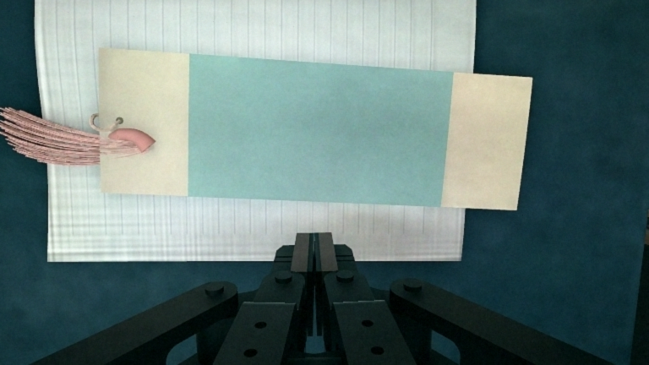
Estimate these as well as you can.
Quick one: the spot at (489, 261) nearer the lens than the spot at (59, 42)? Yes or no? No.
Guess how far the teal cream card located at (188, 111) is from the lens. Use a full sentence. The distance between the lens and the teal cream card located at (188, 111) is 19.4 cm.
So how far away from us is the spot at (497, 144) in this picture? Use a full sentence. Relative to the camera, the spot at (497, 144) sits at a depth of 20.6 cm.
